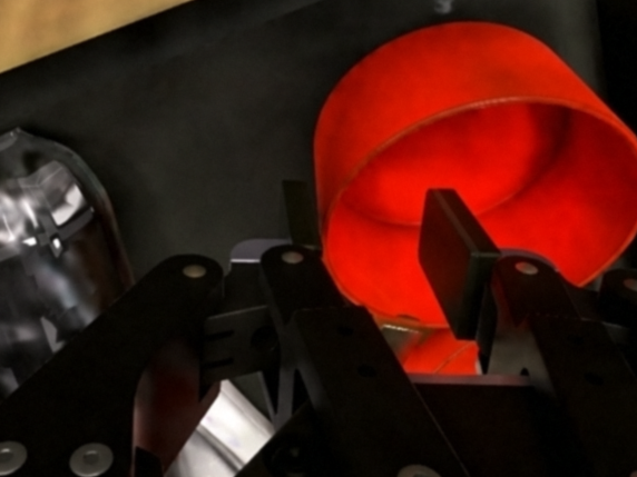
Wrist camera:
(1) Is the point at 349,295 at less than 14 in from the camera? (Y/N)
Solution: Y
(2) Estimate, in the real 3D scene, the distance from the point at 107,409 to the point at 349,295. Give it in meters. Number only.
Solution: 0.122
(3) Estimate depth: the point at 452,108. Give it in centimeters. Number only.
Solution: 15.5
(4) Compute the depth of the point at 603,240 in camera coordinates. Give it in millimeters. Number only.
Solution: 206
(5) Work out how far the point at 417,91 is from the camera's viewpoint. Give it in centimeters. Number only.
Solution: 16.5
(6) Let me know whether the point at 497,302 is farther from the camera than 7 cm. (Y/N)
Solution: Y
